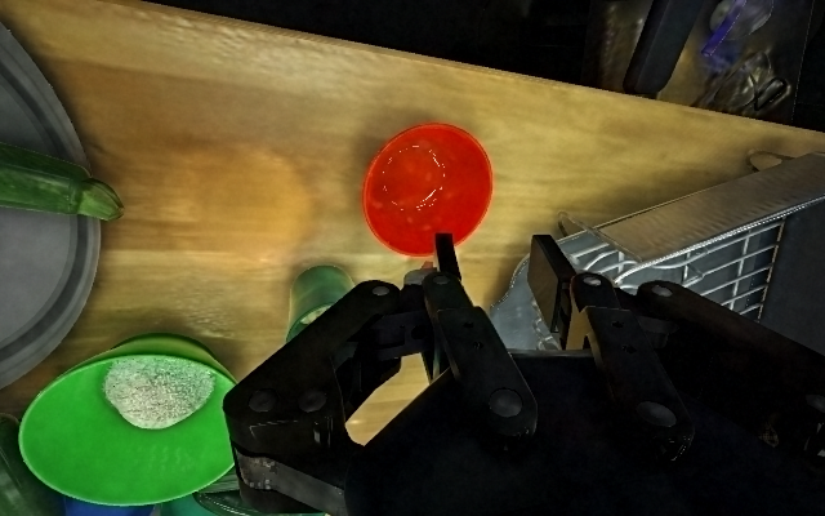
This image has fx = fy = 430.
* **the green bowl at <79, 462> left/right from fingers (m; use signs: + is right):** -0.307
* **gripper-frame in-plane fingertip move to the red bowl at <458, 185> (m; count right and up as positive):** 0.006, -0.032
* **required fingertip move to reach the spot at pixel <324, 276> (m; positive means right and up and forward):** -0.109, -0.098, 0.166
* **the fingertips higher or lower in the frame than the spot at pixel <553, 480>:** higher
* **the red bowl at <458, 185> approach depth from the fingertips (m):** 0.216
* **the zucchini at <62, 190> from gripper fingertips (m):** 0.275
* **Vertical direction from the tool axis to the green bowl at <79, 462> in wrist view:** down
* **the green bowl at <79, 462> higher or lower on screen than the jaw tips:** lower
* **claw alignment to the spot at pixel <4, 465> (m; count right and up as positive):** -0.339, -0.206
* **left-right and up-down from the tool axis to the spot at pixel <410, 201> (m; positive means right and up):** -0.037, -0.048
